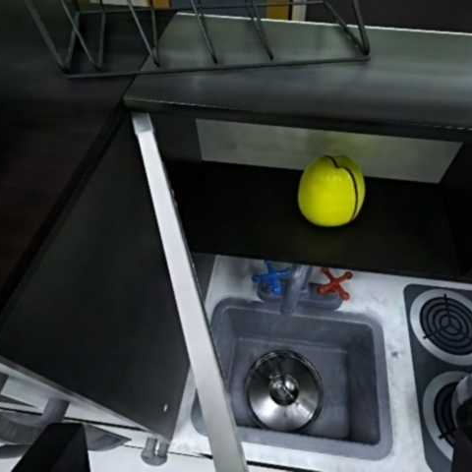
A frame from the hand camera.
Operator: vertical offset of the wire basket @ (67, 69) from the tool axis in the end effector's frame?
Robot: 12.6 centimetres up
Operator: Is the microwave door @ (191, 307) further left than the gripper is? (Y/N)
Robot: Y
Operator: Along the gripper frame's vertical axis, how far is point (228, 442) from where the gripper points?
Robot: 2.4 centimetres down
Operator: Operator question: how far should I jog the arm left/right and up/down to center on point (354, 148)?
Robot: 10.0 centimetres to the right and 8.3 centimetres up
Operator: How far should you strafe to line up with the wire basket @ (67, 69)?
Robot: 12.4 centimetres to the left
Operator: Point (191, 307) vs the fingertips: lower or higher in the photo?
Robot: higher
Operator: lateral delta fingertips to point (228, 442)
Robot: 1.3 centimetres to the left
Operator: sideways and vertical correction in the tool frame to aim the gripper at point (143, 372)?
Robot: 10.4 centimetres to the left and 10.9 centimetres down
